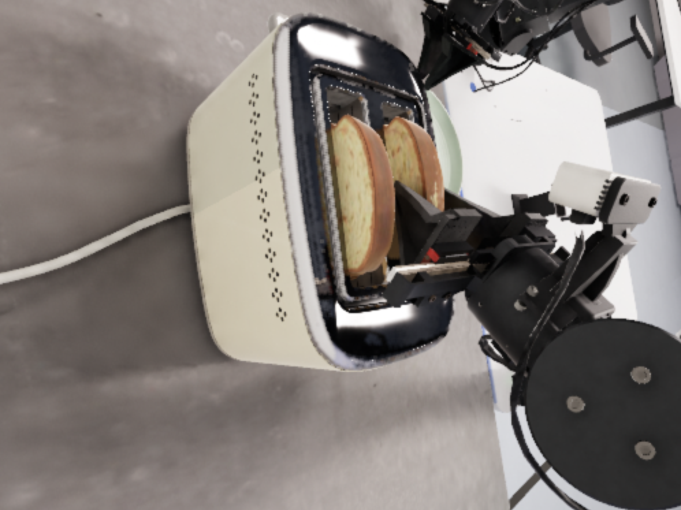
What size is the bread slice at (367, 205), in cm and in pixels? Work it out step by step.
Actual size ≈ 9.3 cm
Edges: (358, 119), (375, 269)
Size in the image = √((375 − 358)² + (269 − 119)²) = 151 px
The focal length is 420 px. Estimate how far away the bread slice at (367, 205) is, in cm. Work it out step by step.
Distance from the camera = focal length × actual size ÷ size in the image = 420 × 9.3 ÷ 151 = 25.9 cm
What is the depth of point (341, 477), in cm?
46.3
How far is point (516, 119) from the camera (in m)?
0.840
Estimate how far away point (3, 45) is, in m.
0.307
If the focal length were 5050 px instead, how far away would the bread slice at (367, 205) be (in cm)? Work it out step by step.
Distance from the camera = focal length × actual size ÷ size in the image = 5050 × 9.3 ÷ 151 = 311.0 cm
